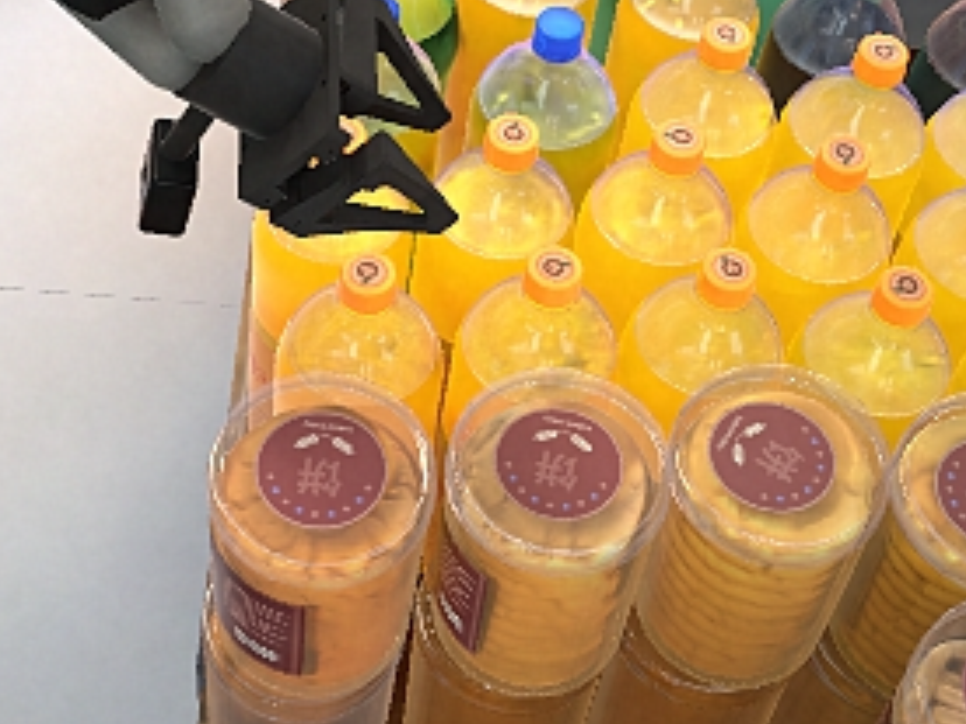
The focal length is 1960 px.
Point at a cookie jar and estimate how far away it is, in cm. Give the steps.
Pixel: (495, 701)
Endpoints: (413, 632), (598, 683)
Size in the image = sqrt((598 - 413)^2 + (683 - 632)^2) = 192 px
Physical size ≈ 10.7 cm
Distance from the camera = focal length * physical size / size in the image = 1960 * 10.7 / 192 = 109.2 cm
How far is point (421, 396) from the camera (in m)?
1.068
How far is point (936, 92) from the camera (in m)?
1.298
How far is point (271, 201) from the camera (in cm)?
88.1
